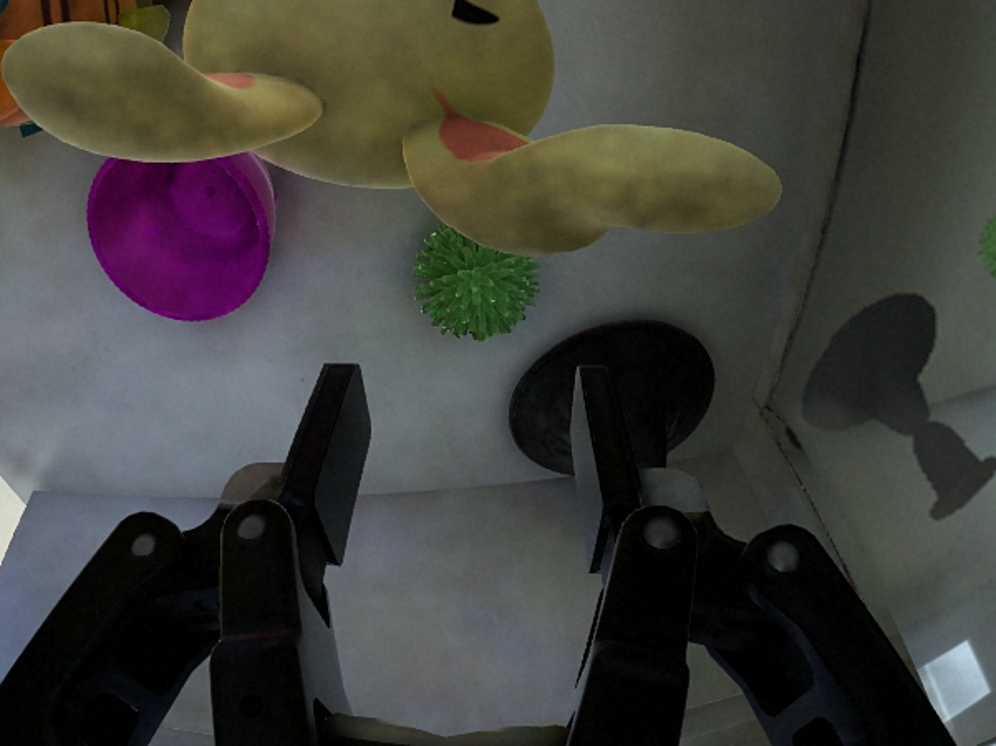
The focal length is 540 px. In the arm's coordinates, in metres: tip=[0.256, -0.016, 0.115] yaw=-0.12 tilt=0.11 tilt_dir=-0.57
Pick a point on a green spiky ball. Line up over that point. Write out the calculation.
Green spiky ball: pixel (469, 297)
Going straight down, the gripper lands at: (459, 293)
Error right in the image ≈ 0.003 m
Error up in the image ≈ -0.005 m
Image right, in the arm's axes = (cos(yaw), sin(yaw)) = (cos(-0.12), sin(-0.12)) = (0.993, -0.120)
Image up, in the arm's axes = (-sin(yaw), cos(yaw)) = (0.120, 0.993)
Move = error right * image right + error up * image up = 0.003 * (0.993, -0.120) + (-0.005) * (0.120, 0.993) = (0.002, -0.005) m
New position = tip + move = (0.256, -0.016) + (0.002, -0.005) = (0.258, -0.021) m
Length of the move = sqrt(0.002^2 + (-0.005)^2) = 0.005 m
Lined up before moving (within 0.02 m)? 0.005 < 0.02, so yes
